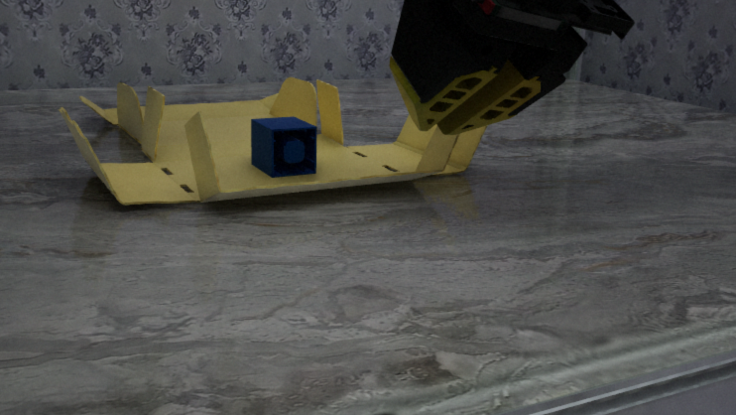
How do the small blue block at column 294, row 157 and the yellow unfolded box at column 181, row 136 compare, which is closer to the camera?
Answer: the small blue block
distance point column 196, row 266 and the small blue block at column 294, row 157
A rough figure will do.
Answer: 16 cm
Quick one: depth of point column 551, row 330? A rough figure will do.
Answer: 31 cm
